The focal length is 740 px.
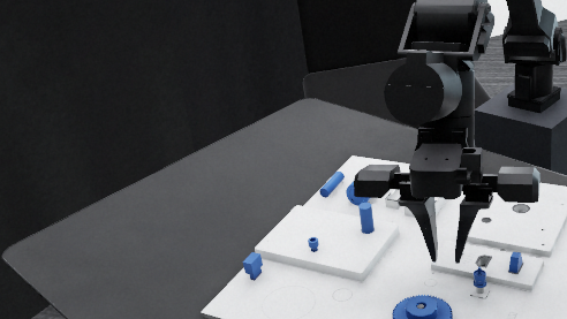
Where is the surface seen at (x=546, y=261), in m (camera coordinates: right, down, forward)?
(0.299, 0.116, 0.827)

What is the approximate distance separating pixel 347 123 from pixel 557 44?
1.151ft

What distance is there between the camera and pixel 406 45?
2.410ft

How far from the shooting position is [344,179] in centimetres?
106.4

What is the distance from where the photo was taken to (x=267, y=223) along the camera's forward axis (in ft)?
3.288

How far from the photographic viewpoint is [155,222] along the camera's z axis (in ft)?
3.451

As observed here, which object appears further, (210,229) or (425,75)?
(210,229)

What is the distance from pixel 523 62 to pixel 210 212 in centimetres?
54.2

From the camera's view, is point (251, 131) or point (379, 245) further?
point (251, 131)

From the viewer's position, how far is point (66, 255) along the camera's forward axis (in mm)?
1014

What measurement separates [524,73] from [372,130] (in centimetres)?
25.5

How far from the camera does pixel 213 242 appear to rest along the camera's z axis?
983 mm

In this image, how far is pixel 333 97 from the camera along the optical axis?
202.8 cm

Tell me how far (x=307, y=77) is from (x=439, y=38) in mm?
1470

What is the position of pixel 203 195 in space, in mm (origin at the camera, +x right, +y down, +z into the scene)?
(-118, 53, 1100)

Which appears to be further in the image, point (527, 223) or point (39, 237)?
point (39, 237)

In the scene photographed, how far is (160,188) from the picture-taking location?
1139 millimetres
